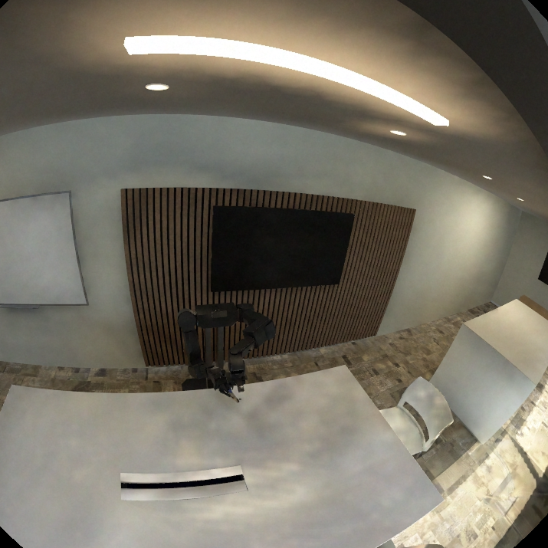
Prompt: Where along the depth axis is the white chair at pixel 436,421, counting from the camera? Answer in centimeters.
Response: about 135.2 centimeters

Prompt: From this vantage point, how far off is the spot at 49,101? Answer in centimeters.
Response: about 72.7 centimeters

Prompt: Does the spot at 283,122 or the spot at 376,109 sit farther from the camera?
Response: the spot at 283,122

